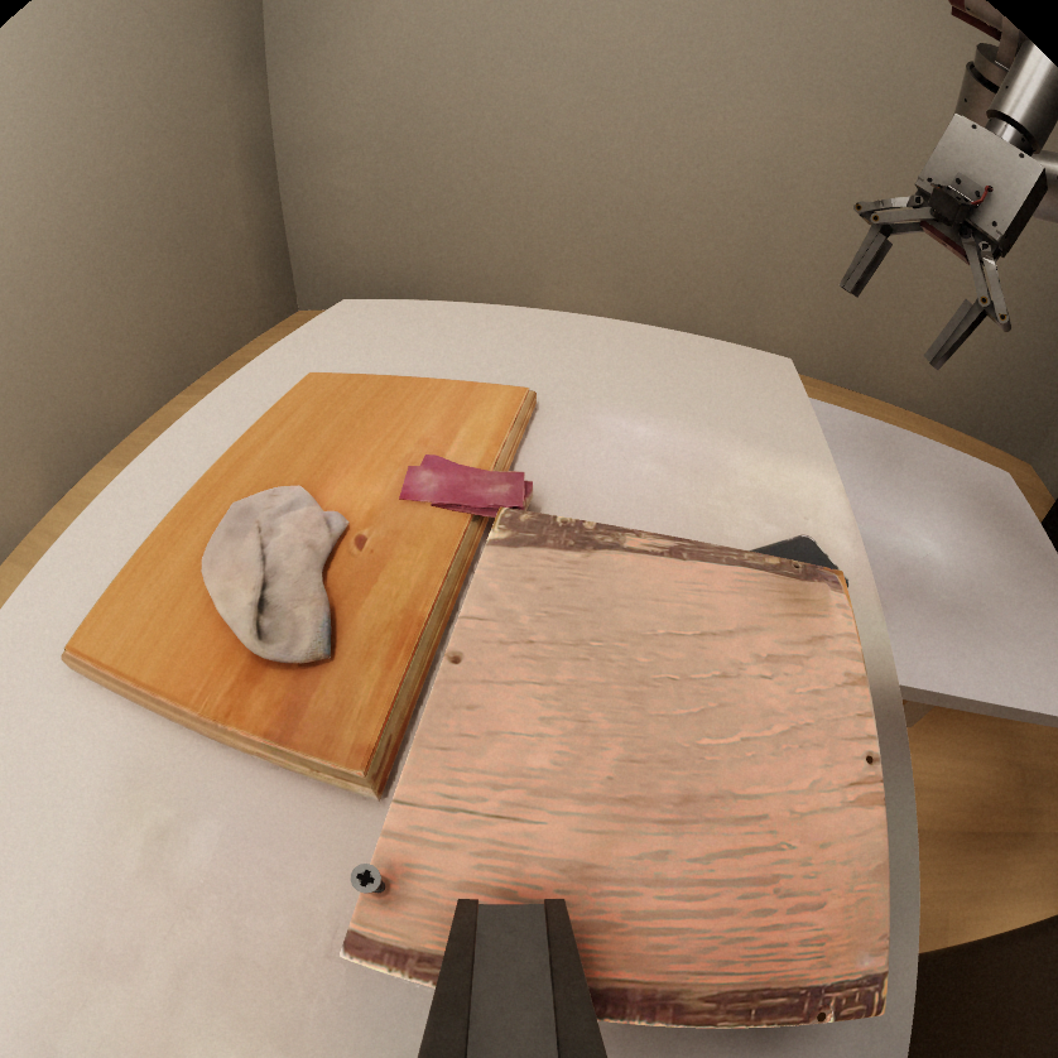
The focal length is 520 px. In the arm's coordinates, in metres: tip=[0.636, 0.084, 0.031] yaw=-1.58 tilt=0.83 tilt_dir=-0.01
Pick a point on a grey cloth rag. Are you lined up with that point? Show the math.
Grey cloth rag: pixel (272, 583)
Where the gripper would land if lowered straight down: (510, 943)
Error right in the image ≈ -0.160 m
Error up in the image ≈ 0.209 m
Image right, in the arm's axes = (cos(yaw), sin(yaw)) = (cos(-1.58), sin(-1.58)) = (-0.009, -1.000)
Image up, in the arm's axes = (-sin(yaw), cos(yaw)) = (1.000, -0.009)
Move = error right × image right + error up × image up = -0.160 × (-0.009, -1.000) + 0.209 × (1.000, -0.009) = (0.210, 0.158) m
Goal = tip + move = (0.636, 0.084) + (0.210, 0.158) = (0.846, 0.242) m
Distance to move = √(0.210² + 0.158²) = 0.263 m
Lined up (within 0.02 m)? 0.263 ≥ 0.02, so no
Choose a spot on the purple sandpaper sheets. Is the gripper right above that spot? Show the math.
Purple sandpaper sheets: pixel (445, 482)
Where the gripper would land if lowered straight down: (510, 943)
Error right in the image ≈ -0.052 m
Error up in the image ≈ 0.326 m
Image right, in the arm's axes = (cos(yaw), sin(yaw)) = (cos(-1.58), sin(-1.58)) = (-0.009, -1.000)
Image up, in the arm's axes = (-sin(yaw), cos(yaw)) = (1.000, -0.009)
Move = error right × image right + error up × image up = -0.052 × (-0.009, -1.000) + 0.326 × (1.000, -0.009) = (0.326, 0.049) m
Goal = tip + move = (0.636, 0.084) + (0.326, 0.049) = (0.962, 0.133) m
Distance to move = √(0.326² + 0.049²) = 0.330 m
Lined up (within 0.02 m)? 0.330 ≥ 0.02, so no
